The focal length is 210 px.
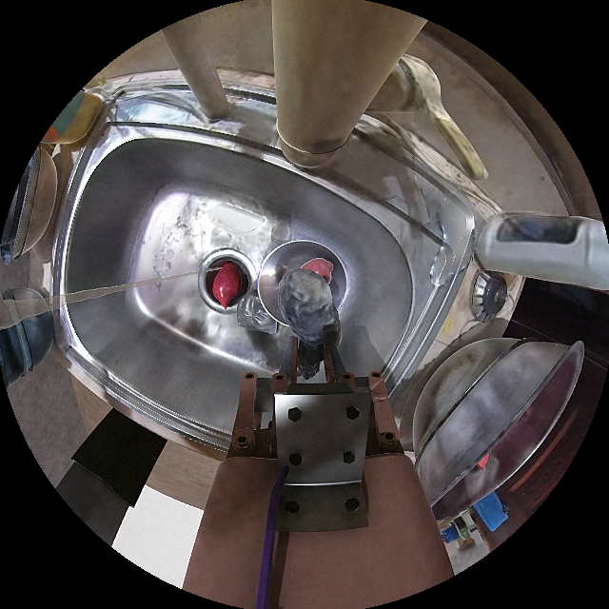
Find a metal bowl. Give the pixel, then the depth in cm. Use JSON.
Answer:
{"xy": [477, 427], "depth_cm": 9.8}

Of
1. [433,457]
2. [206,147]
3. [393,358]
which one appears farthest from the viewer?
[393,358]

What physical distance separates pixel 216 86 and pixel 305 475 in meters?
0.243

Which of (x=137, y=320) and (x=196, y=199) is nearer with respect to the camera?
(x=196, y=199)

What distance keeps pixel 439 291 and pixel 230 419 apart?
1.033 feet

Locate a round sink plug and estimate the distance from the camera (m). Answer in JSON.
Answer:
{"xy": [491, 295], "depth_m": 0.187}

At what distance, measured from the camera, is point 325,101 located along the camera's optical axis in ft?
0.220

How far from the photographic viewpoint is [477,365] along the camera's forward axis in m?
0.144

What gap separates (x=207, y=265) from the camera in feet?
1.111

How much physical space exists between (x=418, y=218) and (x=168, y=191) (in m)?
0.386

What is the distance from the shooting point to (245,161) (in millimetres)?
171

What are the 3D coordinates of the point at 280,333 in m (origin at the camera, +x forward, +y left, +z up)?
(0.374, 0.043, -0.051)

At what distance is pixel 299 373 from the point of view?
1.260 ft

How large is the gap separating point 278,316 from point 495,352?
284 mm

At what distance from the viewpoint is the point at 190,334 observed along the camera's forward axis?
36.2cm

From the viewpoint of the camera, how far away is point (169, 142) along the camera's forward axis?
15.0cm

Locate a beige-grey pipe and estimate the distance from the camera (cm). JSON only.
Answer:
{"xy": [209, 91], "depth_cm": 9.8}

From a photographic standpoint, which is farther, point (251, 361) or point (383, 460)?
point (251, 361)

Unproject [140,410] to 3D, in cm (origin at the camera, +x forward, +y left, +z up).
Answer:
(20.8, 22.7, -14.7)

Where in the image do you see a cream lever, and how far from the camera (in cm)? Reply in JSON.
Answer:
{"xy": [458, 140], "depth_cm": 7.0}

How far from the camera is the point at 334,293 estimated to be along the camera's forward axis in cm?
33.0
